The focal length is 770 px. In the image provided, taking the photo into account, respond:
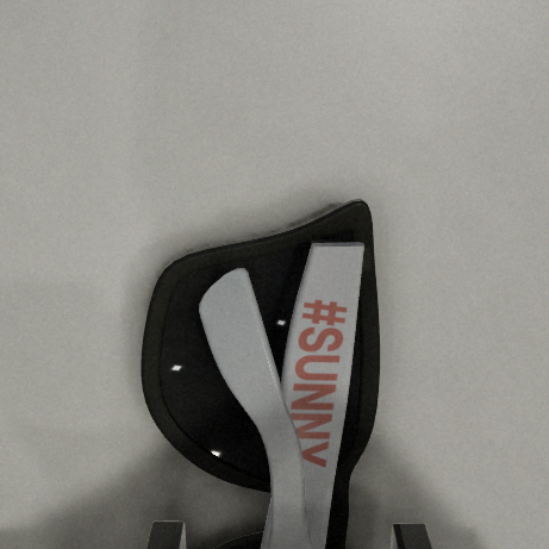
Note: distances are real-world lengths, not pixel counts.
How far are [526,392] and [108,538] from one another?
10.0 cm

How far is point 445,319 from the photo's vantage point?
0.540 ft

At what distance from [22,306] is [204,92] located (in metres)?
0.06

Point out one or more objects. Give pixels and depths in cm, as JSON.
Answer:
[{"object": "black sunglasses", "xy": [297, 325], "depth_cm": 14.1}]

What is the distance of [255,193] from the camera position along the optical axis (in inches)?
6.16

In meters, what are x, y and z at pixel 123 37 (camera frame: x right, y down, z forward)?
(-0.029, -0.046, 0.148)

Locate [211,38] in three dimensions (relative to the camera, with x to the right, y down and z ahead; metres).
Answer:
(-0.012, -0.046, 0.148)

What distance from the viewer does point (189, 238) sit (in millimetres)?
159

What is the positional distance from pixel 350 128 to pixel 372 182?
0.039ft

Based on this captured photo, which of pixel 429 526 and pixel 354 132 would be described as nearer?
pixel 354 132

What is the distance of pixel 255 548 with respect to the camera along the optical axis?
174 mm

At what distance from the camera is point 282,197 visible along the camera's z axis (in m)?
0.16

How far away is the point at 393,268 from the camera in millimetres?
161

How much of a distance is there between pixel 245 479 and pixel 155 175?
6.9cm

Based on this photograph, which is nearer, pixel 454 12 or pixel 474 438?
pixel 454 12

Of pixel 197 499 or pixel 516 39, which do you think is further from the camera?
pixel 197 499

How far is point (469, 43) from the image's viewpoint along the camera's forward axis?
14.9 centimetres

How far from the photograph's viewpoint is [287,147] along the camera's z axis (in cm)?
15.4
